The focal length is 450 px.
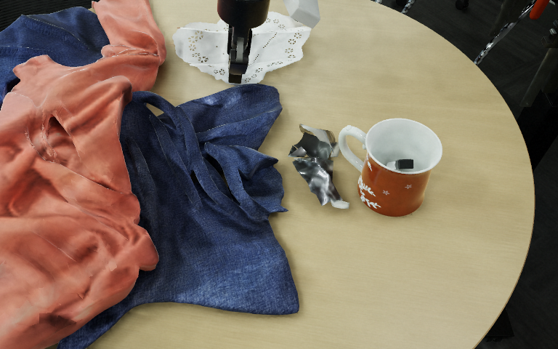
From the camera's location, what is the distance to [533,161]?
39.97 inches

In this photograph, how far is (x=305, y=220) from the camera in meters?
0.587

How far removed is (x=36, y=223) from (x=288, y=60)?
505 mm

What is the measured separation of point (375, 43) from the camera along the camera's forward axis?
836mm

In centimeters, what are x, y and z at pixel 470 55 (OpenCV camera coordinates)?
(83.9, -52.1, 197.8)

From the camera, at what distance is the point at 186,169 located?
582 mm

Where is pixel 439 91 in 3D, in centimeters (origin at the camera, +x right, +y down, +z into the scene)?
(26.5, -13.6, 74.7)

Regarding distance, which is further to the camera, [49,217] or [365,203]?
[365,203]

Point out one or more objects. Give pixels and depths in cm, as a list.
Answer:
- blue cloth (211, 268): 52.6 cm
- red mug (377, 179): 55.5 cm
- grey crumpled wrapper (312, 169): 59.3 cm

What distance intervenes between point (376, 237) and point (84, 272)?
34.0 centimetres

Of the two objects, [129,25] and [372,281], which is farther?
[129,25]

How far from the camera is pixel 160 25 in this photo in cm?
88.2

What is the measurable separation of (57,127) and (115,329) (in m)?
0.278

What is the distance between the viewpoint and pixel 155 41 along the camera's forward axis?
0.798 meters

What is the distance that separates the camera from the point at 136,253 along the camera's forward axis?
48.0cm

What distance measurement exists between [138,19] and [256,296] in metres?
0.594

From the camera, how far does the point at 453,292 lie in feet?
1.711

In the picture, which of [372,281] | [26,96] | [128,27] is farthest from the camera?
[128,27]
